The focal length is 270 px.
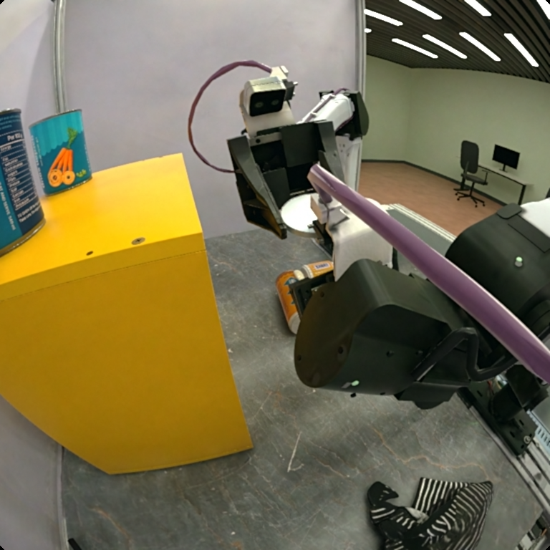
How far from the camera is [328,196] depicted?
0.171 meters

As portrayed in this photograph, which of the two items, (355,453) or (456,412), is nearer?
(355,453)

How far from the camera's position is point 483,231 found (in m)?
0.127

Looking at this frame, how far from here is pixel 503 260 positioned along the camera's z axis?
106 mm

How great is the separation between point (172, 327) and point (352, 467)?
338 millimetres

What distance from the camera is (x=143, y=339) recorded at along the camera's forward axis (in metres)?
0.166

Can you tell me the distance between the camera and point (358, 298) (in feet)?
0.376

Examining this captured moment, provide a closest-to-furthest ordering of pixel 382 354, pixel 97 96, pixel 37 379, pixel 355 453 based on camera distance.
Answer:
pixel 382 354 < pixel 37 379 < pixel 355 453 < pixel 97 96

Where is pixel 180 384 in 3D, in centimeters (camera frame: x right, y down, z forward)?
(-8.1, 9.4, 20.5)

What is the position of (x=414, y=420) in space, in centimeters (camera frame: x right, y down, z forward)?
(23.5, 24.6, 35.9)

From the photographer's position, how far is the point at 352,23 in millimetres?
656

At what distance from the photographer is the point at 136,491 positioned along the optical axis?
26.3 centimetres

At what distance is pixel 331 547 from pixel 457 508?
6.83 inches

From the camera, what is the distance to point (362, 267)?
12.3 centimetres

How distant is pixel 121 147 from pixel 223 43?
0.469 metres

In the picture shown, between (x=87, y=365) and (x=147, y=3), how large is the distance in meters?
0.968

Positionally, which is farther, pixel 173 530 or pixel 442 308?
pixel 173 530
